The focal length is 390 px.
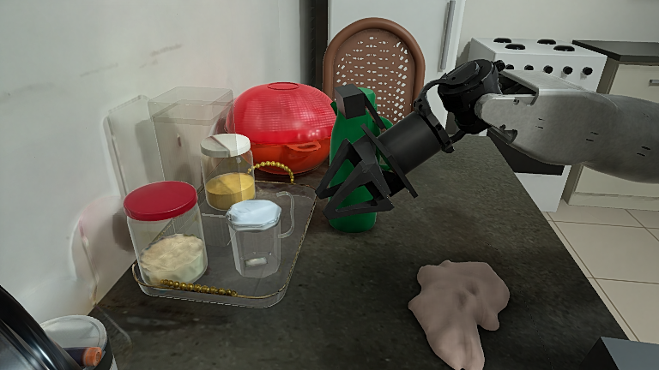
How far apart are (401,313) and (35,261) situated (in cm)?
48.3

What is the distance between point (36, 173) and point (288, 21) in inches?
58.12

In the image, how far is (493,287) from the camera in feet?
1.955

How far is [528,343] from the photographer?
1.750 feet

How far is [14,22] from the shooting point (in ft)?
1.412

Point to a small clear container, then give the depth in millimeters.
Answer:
[250,263], 616 millimeters

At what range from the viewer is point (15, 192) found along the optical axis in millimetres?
447

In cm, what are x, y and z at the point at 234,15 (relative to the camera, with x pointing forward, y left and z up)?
(108.9, 26.2, 46.9)

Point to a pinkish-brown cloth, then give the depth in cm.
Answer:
(446, 312), 54.8 cm

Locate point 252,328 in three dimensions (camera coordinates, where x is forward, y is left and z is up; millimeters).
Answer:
(549, 107, -200)

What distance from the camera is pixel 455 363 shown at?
493 millimetres

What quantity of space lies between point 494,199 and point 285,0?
1254 millimetres

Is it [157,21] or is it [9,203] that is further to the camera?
[157,21]

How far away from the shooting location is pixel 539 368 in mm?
499

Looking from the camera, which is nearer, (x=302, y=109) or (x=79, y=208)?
(x=79, y=208)

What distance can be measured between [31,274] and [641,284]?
2.166 metres

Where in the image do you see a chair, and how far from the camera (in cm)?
[376, 24], 121.1 cm

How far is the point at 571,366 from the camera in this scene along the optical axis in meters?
0.503

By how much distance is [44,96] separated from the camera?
0.476 meters
